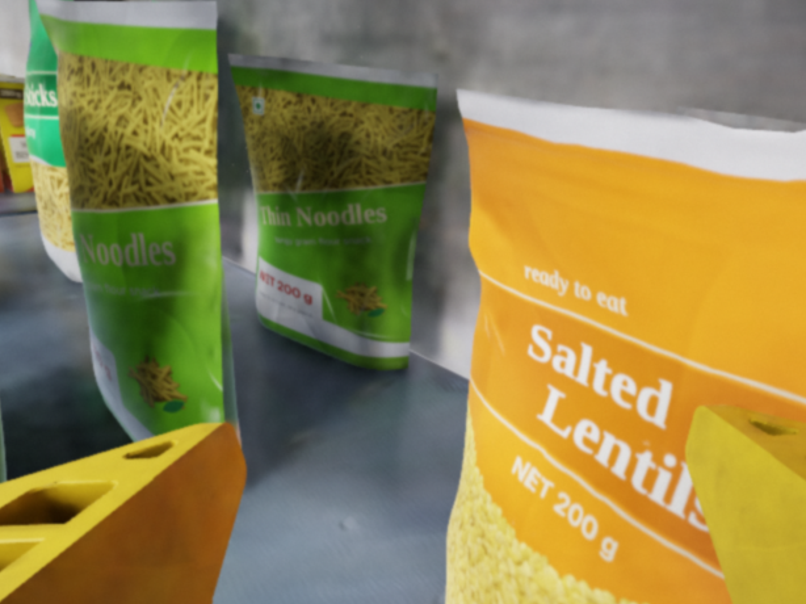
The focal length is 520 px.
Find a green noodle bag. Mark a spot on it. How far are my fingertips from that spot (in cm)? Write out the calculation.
Where the fingertips would meet: pixel (466, 437), depth ≈ 9.6 cm
Green noodle bag: pixel (302, 141), depth ≈ 44.2 cm
Forward = object depth - fingertip depth = 44.2 - 9.6 = 34.6 cm
Right of the fingertips ≈ -14.7 cm
Down from the fingertips ≈ -15.7 cm
Distance = √(forward² + right² + down²) = √(34.6² + (-14.7)² + (-15.7)²) = 40.7 cm
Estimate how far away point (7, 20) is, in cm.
98.8
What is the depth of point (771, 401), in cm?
12.8
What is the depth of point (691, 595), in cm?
14.0
